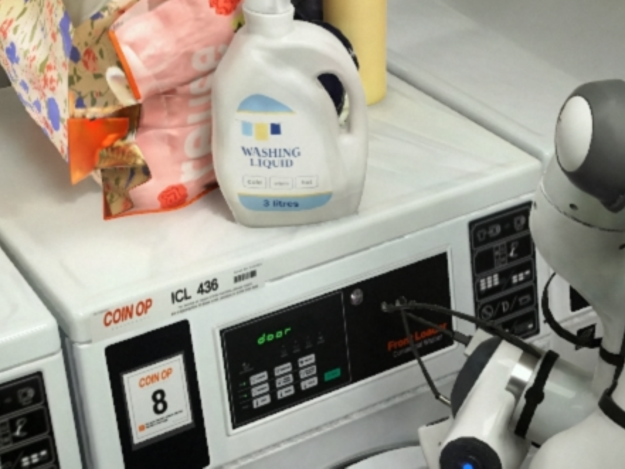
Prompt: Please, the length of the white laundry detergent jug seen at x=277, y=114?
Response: Approximately 0.27 m

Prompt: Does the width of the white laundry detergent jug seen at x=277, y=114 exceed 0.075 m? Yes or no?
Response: Yes

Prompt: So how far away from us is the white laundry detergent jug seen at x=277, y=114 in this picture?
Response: Approximately 1.57 m

